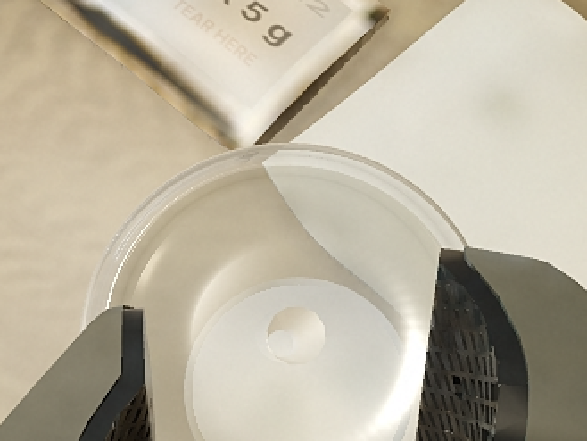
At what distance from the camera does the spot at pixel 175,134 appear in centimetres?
35.3 cm
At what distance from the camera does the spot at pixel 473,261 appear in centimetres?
9.7 cm
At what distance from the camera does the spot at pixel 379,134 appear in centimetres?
34.6 cm
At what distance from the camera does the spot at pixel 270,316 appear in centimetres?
29.4 cm
